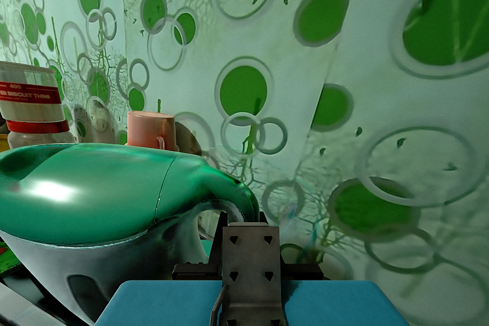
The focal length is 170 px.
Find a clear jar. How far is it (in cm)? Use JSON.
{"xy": [26, 99], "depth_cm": 36.8}
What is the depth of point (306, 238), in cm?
31.6
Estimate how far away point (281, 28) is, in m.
0.254
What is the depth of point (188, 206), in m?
0.108
